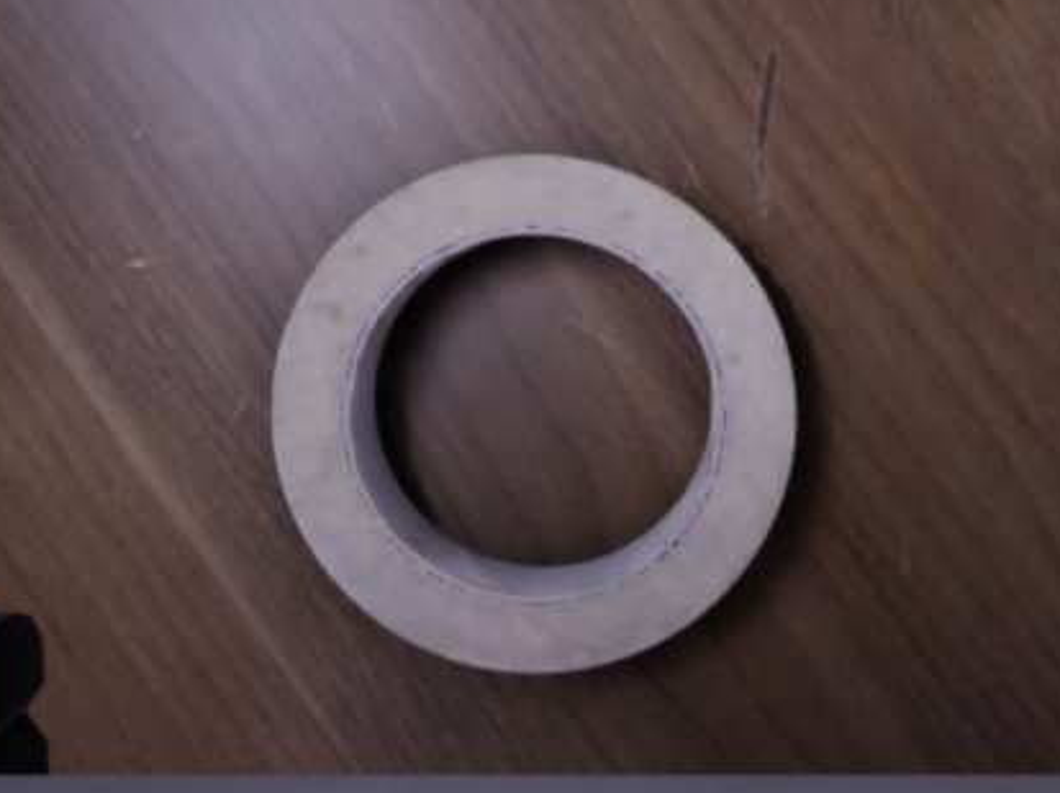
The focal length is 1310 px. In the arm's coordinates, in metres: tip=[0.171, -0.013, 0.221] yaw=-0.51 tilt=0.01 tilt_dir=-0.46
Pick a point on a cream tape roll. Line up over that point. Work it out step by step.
Cream tape roll: pixel (476, 596)
Spot straight below the gripper: (628, 361)
Gap right in the picture ≈ -0.032 m
Gap up in the picture ≈ -0.049 m
Picture right, in the arm's axes = (cos(yaw), sin(yaw)) = (cos(-0.51), sin(-0.51)) = (0.873, -0.488)
Picture up, in the arm's axes = (-sin(yaw), cos(yaw)) = (0.488, 0.873)
Move = gap right × picture right + gap up × picture up = -0.032 × (0.873, -0.488) + (-0.049) × (0.488, 0.873) = (-0.052, -0.027) m
Goal = tip + move = (0.171, -0.013) + (-0.052, -0.027) = (0.119, -0.040) m
Length of the move = √((-0.052)² + (-0.027)²) = 0.059 m
Lined up before moving (within 0.02 m)? 0.059 ≥ 0.02, so no
